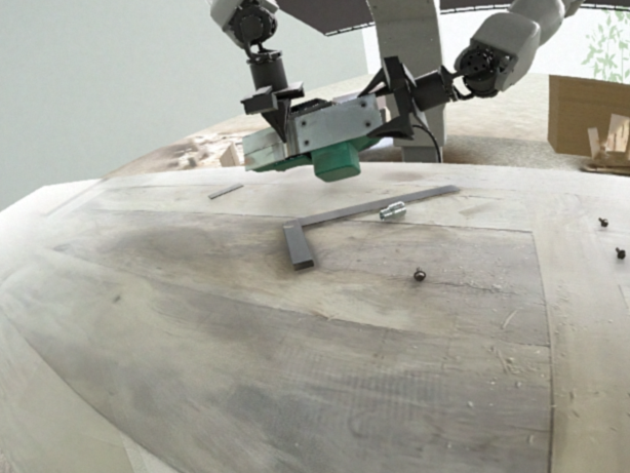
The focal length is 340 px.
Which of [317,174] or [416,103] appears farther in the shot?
[317,174]

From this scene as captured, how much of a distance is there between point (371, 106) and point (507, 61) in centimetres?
24.5

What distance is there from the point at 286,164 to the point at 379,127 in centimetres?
19.4

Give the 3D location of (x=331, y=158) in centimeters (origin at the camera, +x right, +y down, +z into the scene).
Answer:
(3.0, -13.8, 59.4)

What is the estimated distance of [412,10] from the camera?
767mm

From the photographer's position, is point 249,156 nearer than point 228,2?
No

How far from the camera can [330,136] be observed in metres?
0.586

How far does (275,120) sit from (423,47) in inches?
22.39

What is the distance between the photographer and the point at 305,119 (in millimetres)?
608

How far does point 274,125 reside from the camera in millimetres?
567

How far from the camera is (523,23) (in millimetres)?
422

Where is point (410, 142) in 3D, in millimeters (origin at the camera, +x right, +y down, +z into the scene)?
(295, -291, 997)

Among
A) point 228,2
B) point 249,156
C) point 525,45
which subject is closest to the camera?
point 525,45

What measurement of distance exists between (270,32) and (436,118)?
2.038 ft

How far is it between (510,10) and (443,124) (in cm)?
48.6

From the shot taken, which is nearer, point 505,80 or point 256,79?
point 505,80

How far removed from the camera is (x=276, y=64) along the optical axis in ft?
1.664

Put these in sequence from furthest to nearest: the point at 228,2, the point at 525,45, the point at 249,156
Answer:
the point at 249,156
the point at 228,2
the point at 525,45

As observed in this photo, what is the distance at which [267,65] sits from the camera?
0.501m

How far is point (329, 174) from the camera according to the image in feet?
2.024

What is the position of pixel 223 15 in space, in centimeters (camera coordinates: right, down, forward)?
(-16.2, -38.4, 49.5)

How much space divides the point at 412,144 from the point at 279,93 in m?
0.596

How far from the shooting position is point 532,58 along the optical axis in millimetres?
459
